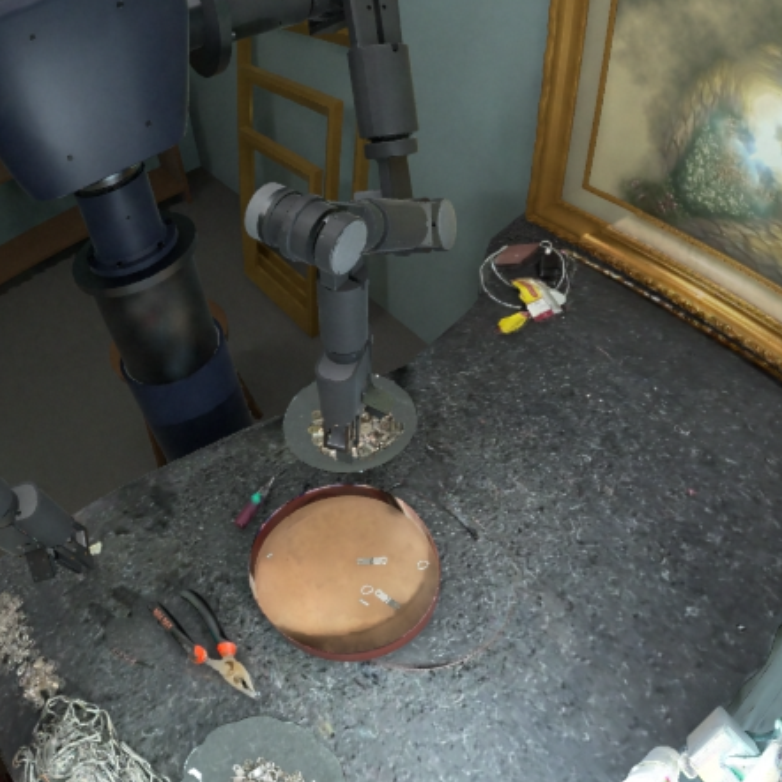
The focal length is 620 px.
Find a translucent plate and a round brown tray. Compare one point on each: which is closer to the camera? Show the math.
Translucent plate: at (294, 411), depth ≈ 86.1 cm
Round brown tray: at (299, 597), depth ≈ 70.1 cm
Depths: 70.1 < 86.1
Closer to the camera: round brown tray
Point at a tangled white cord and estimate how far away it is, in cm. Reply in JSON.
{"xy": [108, 777], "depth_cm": 53.2}
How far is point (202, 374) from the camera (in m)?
0.895
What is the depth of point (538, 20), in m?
0.995
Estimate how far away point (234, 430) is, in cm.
102.6
